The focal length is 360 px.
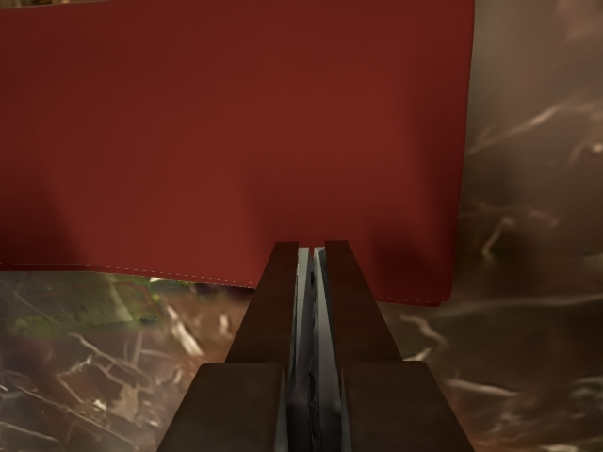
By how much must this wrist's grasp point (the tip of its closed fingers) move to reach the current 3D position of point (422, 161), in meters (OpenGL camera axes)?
(0.042, 0.035, -0.061)

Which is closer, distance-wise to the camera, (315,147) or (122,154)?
(315,147)

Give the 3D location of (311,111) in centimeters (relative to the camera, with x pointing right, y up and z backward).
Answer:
(0.4, 4.3, -13.7)

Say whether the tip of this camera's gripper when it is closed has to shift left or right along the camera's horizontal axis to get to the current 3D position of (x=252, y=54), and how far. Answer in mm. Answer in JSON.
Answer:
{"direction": "left", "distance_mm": 20}

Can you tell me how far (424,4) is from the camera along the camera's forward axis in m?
0.12

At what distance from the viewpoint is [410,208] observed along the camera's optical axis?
14.1cm

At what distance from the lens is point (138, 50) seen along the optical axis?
0.14 metres

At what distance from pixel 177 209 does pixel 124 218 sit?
3.2cm

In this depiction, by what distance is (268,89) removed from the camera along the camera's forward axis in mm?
138

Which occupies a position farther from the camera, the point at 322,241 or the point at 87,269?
the point at 87,269

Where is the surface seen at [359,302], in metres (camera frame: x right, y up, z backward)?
(0.008, -0.010, -0.048)

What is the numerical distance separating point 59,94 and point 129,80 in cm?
3.9

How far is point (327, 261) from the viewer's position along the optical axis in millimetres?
61

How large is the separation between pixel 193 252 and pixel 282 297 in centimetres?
13.6

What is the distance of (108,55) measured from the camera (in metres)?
0.15

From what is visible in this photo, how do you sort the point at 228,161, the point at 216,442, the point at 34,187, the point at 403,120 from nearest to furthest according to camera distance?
the point at 216,442, the point at 403,120, the point at 228,161, the point at 34,187

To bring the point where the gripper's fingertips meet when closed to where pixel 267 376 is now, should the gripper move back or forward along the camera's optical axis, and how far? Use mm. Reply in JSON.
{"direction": "back", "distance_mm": 42}

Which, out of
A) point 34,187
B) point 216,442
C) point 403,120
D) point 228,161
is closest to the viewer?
point 216,442

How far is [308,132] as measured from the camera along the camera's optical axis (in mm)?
140

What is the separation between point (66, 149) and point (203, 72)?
0.276ft

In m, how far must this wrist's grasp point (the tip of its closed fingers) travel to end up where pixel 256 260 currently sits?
0.10

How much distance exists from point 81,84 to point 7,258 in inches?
4.68

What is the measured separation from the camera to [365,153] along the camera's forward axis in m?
0.14

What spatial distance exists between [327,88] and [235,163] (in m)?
0.05

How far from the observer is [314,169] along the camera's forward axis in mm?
145

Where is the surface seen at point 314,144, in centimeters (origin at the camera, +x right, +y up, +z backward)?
(0.5, 3.2, -14.1)

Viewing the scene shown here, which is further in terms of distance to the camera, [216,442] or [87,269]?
[87,269]
